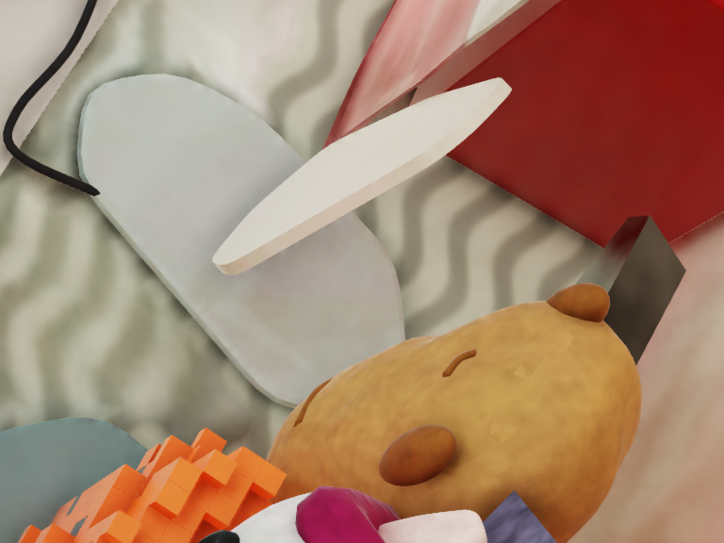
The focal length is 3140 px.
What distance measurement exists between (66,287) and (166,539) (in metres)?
0.128

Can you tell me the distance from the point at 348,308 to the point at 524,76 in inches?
3.62

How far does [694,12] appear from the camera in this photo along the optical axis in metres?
0.859

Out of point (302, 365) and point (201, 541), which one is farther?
point (302, 365)

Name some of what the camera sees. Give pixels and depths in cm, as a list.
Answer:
- phone stand (156, 150): 94.8 cm

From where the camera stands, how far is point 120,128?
0.945 metres

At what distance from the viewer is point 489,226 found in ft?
3.250

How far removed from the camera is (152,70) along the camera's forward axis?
3.151 feet

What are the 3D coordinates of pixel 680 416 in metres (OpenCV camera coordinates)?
(0.092, 0.042, 0.908)

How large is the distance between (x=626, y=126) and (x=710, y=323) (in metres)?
0.063

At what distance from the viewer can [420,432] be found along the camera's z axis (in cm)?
81.3

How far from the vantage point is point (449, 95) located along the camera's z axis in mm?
897

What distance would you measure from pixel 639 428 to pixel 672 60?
0.117 m

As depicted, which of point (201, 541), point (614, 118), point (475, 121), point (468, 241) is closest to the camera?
point (201, 541)

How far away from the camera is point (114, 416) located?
926mm

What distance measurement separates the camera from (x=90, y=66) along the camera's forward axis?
95.3cm

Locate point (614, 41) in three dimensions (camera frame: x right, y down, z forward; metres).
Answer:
(0.071, -0.065, 0.889)

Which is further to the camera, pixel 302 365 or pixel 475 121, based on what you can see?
pixel 302 365
